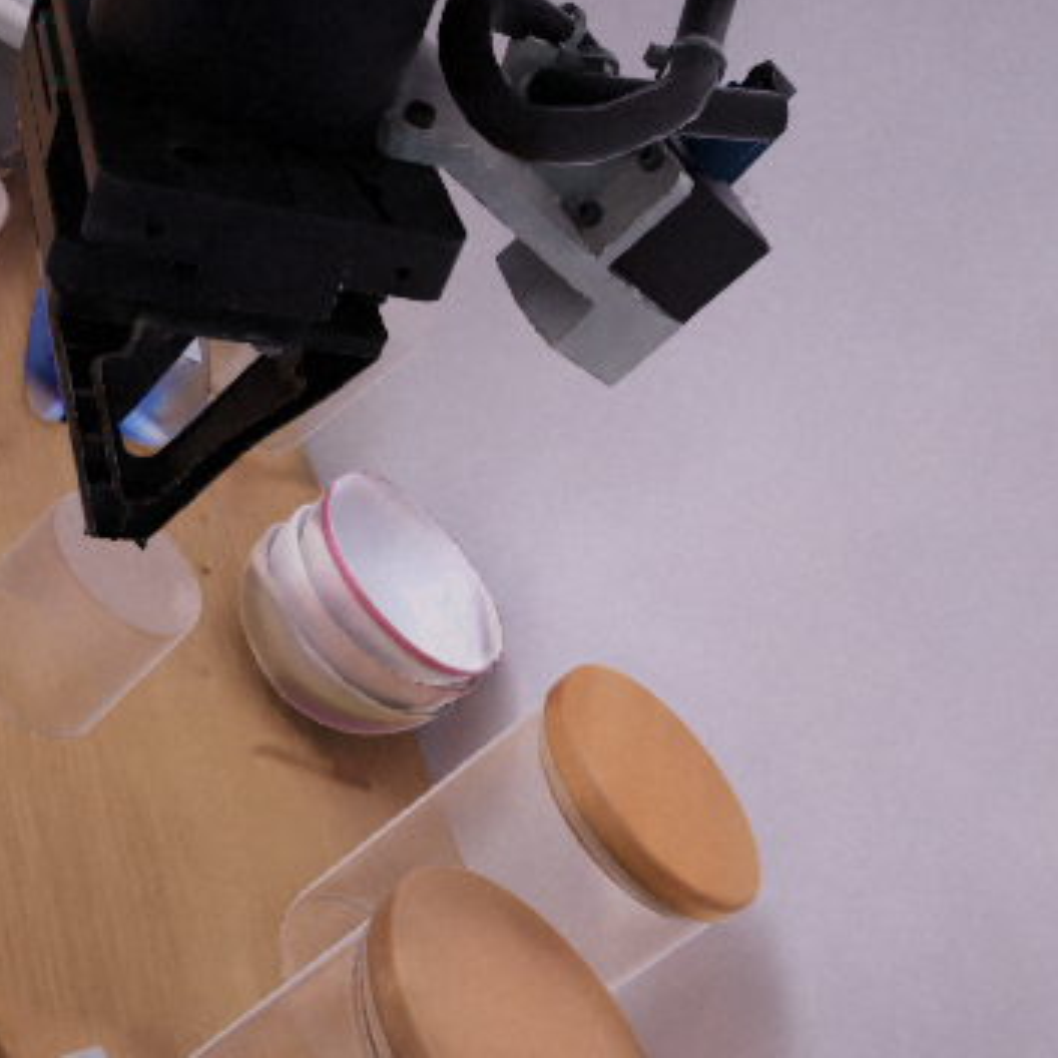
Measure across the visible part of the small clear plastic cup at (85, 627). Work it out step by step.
True size ≈ 6.8 cm
Opposite edges: (7, 550), (138, 680)
Apparent size = √((138 - 7)² + (680 - 550)²) = 185 px
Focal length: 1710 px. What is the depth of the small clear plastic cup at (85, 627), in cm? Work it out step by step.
Distance from the camera = focal length · true size / apparent size = 1710 · 6.8 / 185 = 62.9 cm
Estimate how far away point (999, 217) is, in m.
0.70
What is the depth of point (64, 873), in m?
0.60
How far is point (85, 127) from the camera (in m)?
0.27
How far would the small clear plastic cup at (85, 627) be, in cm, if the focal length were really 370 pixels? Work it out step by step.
Distance from the camera = focal length · true size / apparent size = 370 · 6.8 / 185 = 13.6 cm
